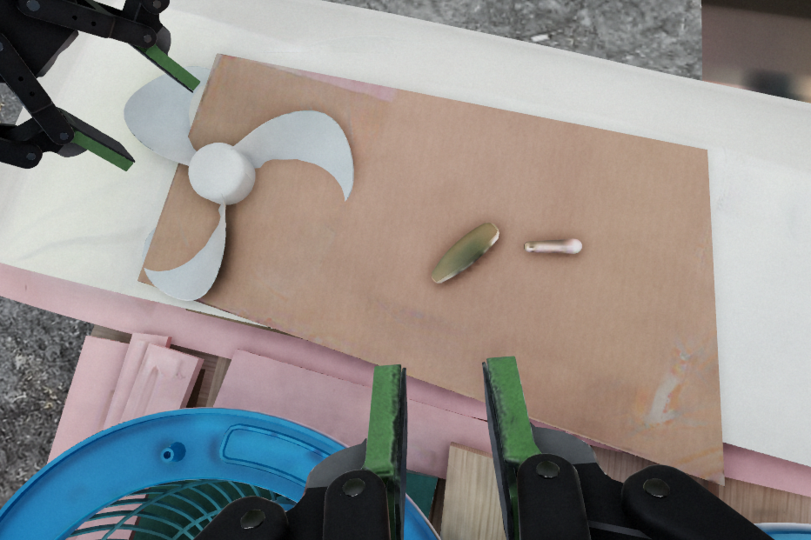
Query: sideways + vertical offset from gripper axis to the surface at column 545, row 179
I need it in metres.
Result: Right 0.082 meters, then down 0.017 meters
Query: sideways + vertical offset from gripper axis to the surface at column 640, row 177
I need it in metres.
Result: Right 0.146 meters, then down 0.014 meters
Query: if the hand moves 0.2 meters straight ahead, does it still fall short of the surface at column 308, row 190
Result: Yes
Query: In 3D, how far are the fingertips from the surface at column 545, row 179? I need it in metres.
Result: 0.280 meters
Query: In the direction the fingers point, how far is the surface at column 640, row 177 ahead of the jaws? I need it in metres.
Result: 0.261 meters
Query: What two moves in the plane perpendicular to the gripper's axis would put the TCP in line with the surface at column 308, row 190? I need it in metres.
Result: Left 0.087 meters, then down 0.029 meters
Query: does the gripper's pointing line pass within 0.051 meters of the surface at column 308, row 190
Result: No
